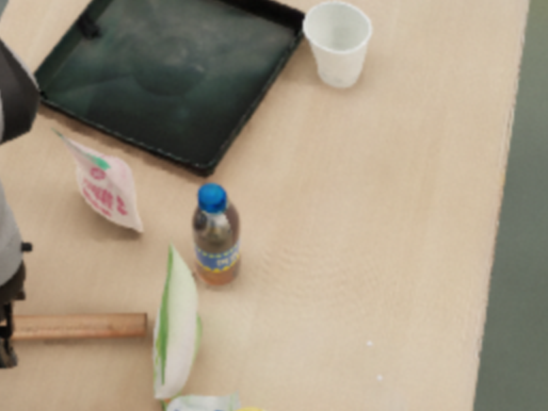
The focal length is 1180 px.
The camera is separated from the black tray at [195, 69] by 1.56 m.
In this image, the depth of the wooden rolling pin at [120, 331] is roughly 1.33 m.
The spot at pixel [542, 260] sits 2.23 m from the camera.
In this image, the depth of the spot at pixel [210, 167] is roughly 1.44 m.
